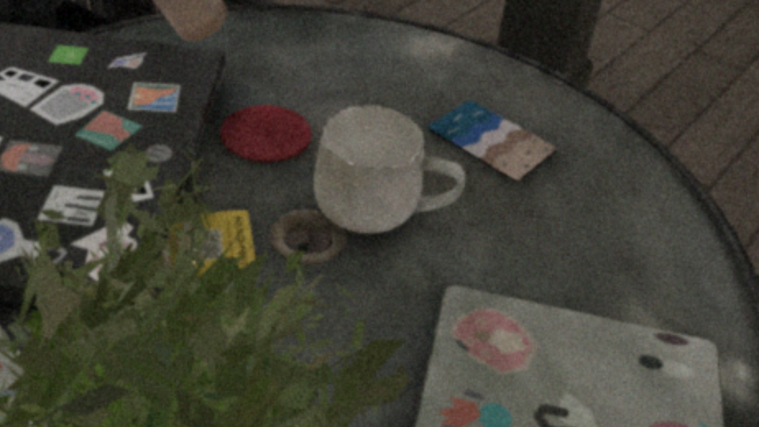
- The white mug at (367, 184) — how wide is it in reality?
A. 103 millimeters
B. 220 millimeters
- A
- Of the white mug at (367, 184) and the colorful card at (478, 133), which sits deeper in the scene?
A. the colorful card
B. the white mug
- A
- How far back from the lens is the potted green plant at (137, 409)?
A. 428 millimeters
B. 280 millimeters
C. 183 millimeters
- A
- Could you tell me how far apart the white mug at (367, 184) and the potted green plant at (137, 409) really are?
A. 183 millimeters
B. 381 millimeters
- B
